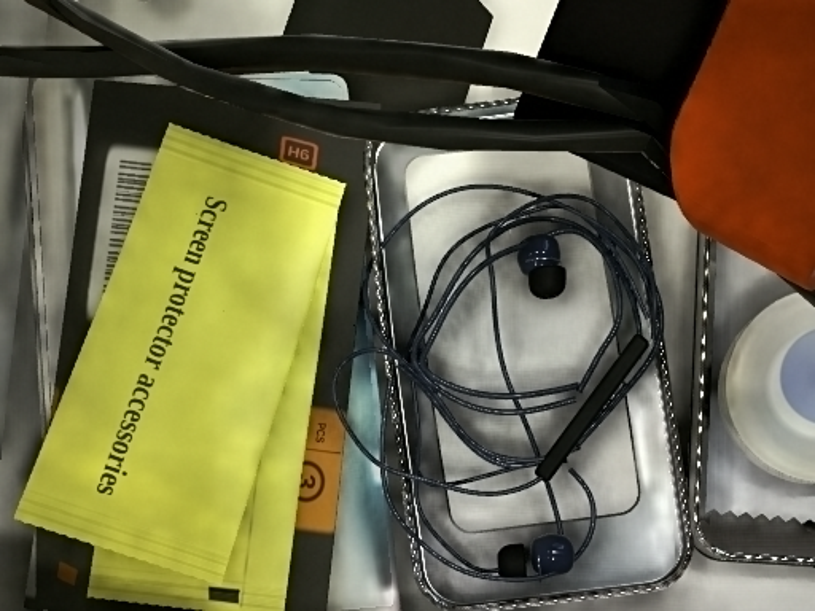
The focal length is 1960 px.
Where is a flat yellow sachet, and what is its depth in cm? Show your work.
Pixel: (161, 425)
Endpoints: (117, 552), (248, 149)
Size in pixels = √((248 - 117)² + (552 - 149)²) = 424 px
True size ≈ 12.8 cm
Distance = focal length × true size / size in pixels = 1960 × 12.8 / 424 = 59.2 cm
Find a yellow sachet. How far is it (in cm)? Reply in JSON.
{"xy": [258, 565], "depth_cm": 57.8}
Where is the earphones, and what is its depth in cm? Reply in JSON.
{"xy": [543, 252], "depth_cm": 59.3}
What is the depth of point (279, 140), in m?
0.61
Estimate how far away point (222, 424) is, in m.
0.58
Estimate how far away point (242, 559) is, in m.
0.58
